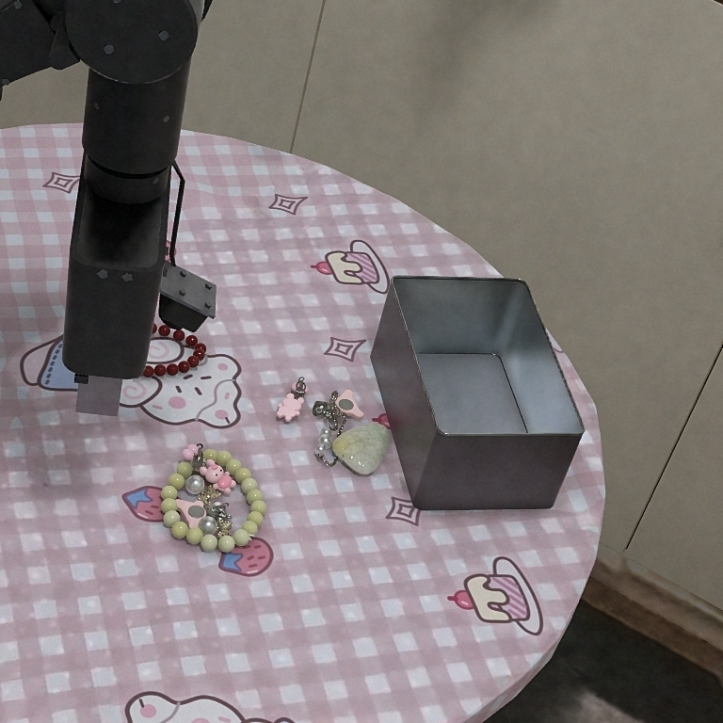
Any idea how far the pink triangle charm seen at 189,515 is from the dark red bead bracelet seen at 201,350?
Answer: 141 mm
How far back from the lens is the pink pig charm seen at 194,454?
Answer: 1001 mm
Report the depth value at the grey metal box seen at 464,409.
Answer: 1102 mm
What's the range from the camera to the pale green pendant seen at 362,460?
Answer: 1036 mm
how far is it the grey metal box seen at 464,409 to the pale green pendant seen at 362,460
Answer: 99 mm
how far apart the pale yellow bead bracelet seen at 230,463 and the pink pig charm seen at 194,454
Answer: 24 mm
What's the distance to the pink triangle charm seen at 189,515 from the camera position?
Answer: 979 mm
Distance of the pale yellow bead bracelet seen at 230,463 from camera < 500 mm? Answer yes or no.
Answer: no
